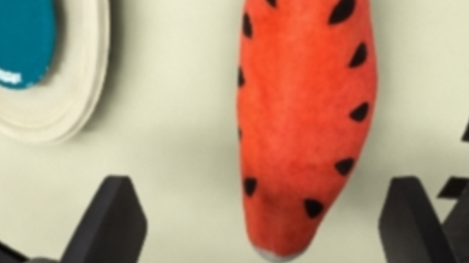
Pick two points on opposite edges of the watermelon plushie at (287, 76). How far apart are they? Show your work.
Real span ≈ 5.2 cm
Edge pixels: (237, 76), (377, 76)
Span in the image = 377 − 237 = 140 px
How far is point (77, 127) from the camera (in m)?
0.15
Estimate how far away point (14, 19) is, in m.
0.13
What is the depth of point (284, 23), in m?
0.09
